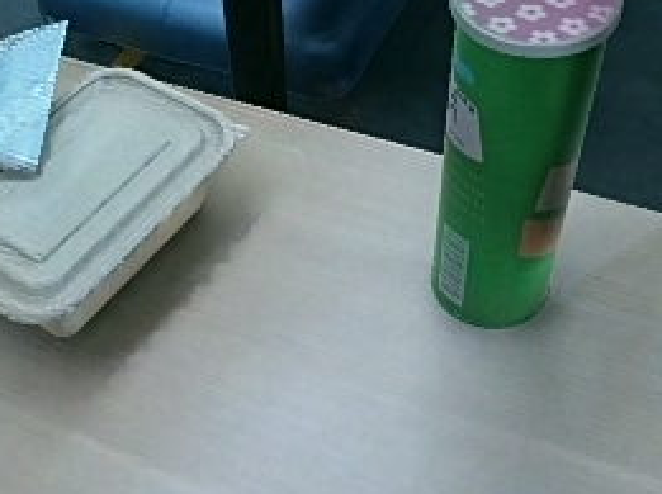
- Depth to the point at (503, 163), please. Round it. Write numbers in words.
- forty-nine centimetres
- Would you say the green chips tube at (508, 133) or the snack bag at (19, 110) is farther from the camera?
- the snack bag
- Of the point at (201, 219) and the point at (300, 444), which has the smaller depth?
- the point at (300, 444)
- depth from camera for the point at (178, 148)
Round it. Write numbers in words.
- sixty centimetres
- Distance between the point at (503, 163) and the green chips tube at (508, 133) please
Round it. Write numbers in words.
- two centimetres
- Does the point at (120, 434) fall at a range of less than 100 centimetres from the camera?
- yes
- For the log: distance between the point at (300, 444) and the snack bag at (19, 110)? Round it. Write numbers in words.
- twenty-five centimetres
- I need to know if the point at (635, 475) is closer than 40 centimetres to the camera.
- no
